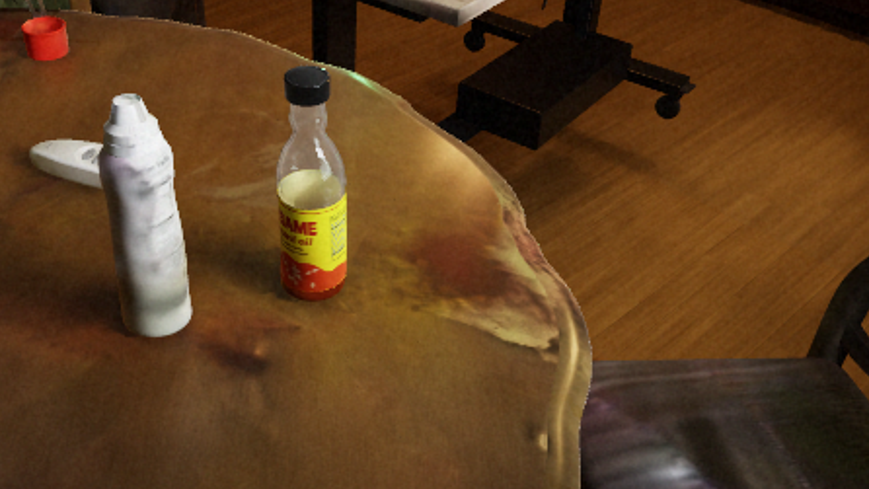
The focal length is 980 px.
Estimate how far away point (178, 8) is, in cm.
225.2
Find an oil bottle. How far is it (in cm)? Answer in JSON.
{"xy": [314, 195], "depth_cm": 76.7}
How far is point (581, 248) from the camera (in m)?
2.140
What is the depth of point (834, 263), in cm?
210.9
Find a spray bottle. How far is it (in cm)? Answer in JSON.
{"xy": [147, 158], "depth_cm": 70.7}
